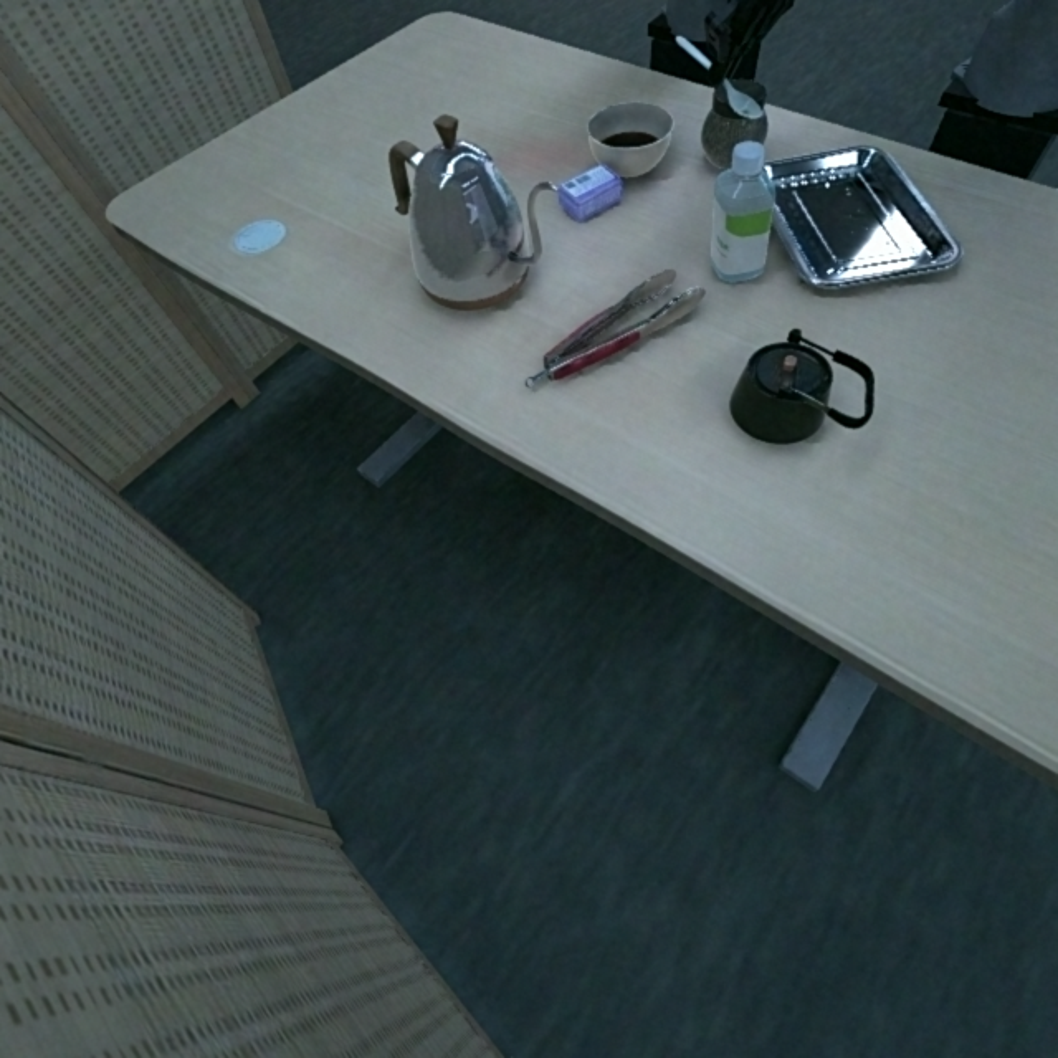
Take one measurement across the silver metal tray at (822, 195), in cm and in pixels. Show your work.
Physical size ≈ 19.4 cm
Opposite edges: (773, 229), (929, 203)
Apparent size = √((929 - 773)² + (229 - 203)²) = 158 px
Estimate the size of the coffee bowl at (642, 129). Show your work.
Physical size ≈ 11.1 cm
Opposite edges: (588, 139), (670, 139)
Apparent size = 670 - 588 = 82 px
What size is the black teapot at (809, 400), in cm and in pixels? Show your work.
Physical size ≈ 12.3 cm
Opposite edges: (743, 367), (861, 426)
Apparent size = √((861 - 743)² + (426 - 367)²) = 132 px
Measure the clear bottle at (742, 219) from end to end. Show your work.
Physical size ≈ 11.8 cm
Opposite edges: (739, 280), (745, 177)
Apparent size = √((745 - 739)² + (280 - 177)²) = 103 px
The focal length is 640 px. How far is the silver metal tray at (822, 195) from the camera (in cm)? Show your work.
Distance from the camera = focal length · physical size / apparent size = 640 · 19.4 / 158 = 78.6 cm
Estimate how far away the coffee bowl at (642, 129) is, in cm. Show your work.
Distance from the camera = focal length · physical size / apparent size = 640 · 11.1 / 82 = 86.6 cm
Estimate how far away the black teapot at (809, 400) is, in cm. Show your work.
Distance from the camera = focal length · physical size / apparent size = 640 · 12.3 / 132 = 59.6 cm
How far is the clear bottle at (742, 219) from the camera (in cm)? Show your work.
Distance from the camera = focal length · physical size / apparent size = 640 · 11.8 / 103 = 73.3 cm
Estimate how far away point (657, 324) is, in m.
0.732
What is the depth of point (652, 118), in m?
0.906
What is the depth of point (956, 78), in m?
0.926
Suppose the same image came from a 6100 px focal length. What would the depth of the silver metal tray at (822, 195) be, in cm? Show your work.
Distance from the camera = focal length · physical size / apparent size = 6100 · 19.4 / 158 = 749.0 cm
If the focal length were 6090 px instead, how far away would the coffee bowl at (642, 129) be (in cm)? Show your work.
Distance from the camera = focal length · physical size / apparent size = 6090 · 11.1 / 82 = 824.4 cm
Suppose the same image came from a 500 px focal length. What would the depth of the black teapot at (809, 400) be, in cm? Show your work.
Distance from the camera = focal length · physical size / apparent size = 500 · 12.3 / 132 = 46.6 cm
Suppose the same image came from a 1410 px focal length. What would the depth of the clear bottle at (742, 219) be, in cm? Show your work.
Distance from the camera = focal length · physical size / apparent size = 1410 · 11.8 / 103 = 161.5 cm
